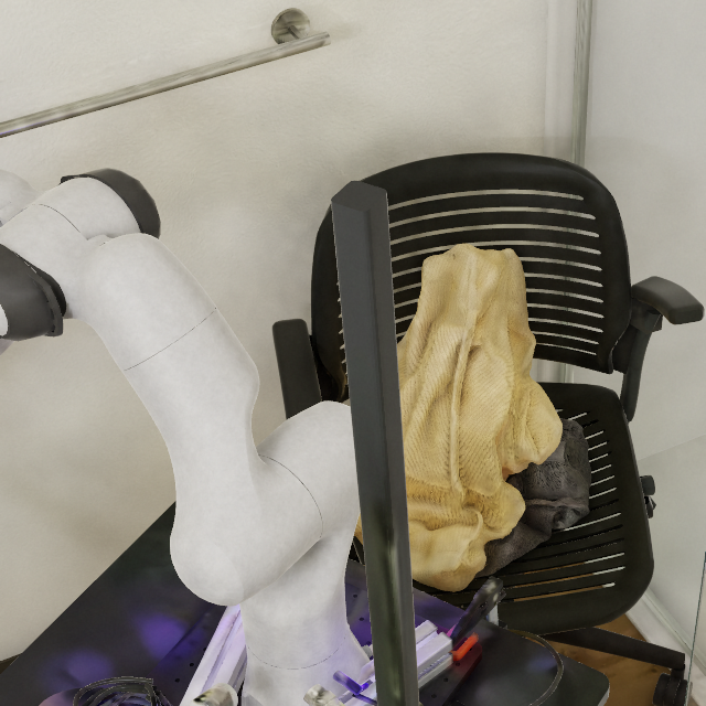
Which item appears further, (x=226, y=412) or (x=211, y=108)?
(x=211, y=108)

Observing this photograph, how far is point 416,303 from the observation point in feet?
7.587

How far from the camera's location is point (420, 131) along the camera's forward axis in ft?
7.584

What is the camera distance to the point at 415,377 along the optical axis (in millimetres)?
2198

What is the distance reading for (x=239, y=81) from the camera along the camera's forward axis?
2.124 meters

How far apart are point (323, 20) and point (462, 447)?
24.36 inches

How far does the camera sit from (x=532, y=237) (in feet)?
7.462

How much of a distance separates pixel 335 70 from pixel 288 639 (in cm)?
91.6

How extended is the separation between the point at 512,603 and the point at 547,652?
408 millimetres

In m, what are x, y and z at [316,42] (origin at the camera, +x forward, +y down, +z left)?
(2.056, -0.411, 0.049)

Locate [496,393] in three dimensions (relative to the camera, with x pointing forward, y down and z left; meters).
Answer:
(2.176, 0.056, -0.202)

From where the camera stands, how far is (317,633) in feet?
5.203

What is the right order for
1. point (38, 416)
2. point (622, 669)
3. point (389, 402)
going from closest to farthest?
point (389, 402) → point (38, 416) → point (622, 669)

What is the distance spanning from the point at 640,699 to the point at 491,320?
0.774 metres

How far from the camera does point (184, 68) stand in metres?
2.076

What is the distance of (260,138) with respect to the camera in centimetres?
219.4

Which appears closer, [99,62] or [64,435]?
[99,62]
